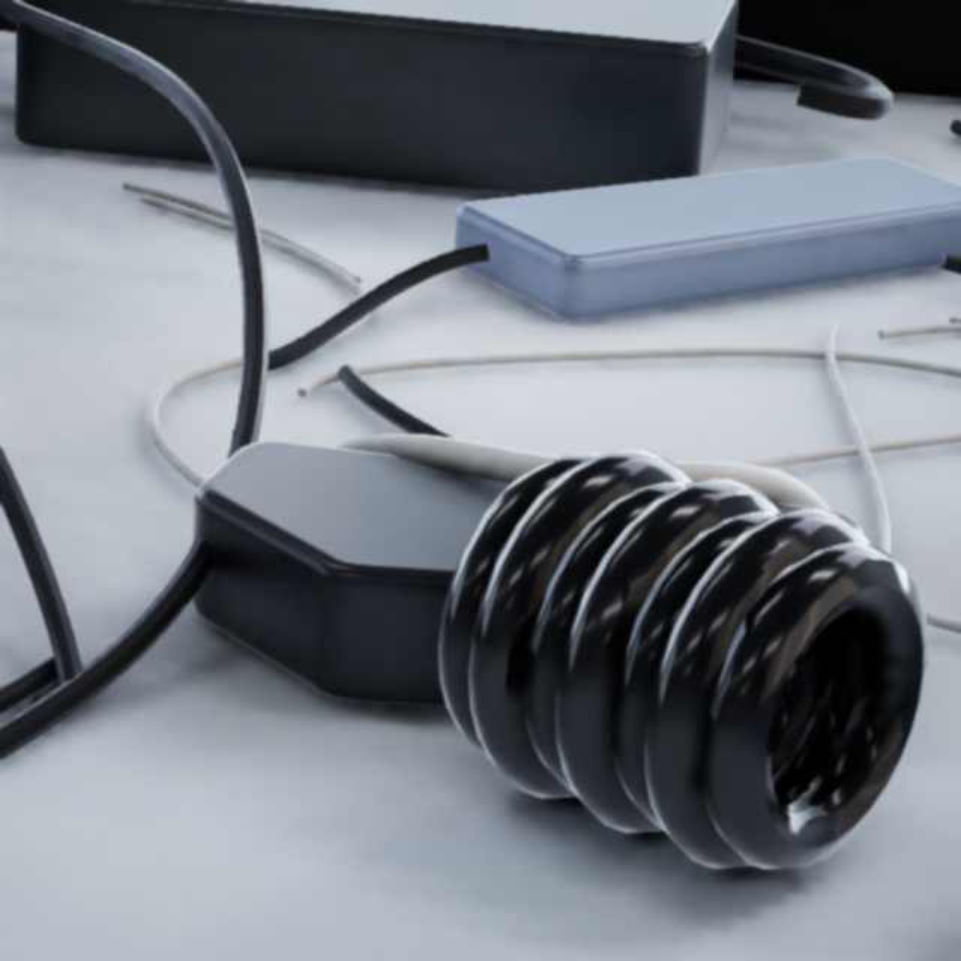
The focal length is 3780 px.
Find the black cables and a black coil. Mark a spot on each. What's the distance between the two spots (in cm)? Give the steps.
Black cables: at (244, 204), depth ≈ 78.2 cm
Black coil: at (697, 709), depth ≈ 58.7 cm
Difference in the image plane ≈ 12.4 cm
Depth difference = 78.2 − 58.7 = 19.5 cm
Distance = √(difference in the image plane² + depth difference²) = √(12.4² + 19.5²) = 23.1 cm
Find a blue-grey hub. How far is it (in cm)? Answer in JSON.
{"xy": [904, 207], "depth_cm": 92.6}
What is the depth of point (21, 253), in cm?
90.5
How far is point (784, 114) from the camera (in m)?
1.06
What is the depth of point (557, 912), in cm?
60.1
